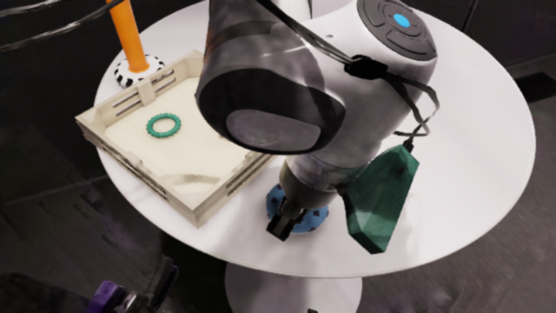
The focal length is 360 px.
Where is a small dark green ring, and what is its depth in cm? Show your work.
Position in the image: (177, 120)
Opposite edges: (145, 125), (181, 125)
Span in the image = 181 - 145 = 36 px
Actual span ≈ 6.5 cm
Depth = focal length × actual span / span in the image = 360 × 6.5 / 36 = 65.0 cm
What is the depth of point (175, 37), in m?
0.902
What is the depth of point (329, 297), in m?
1.530
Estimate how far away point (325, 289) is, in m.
1.551
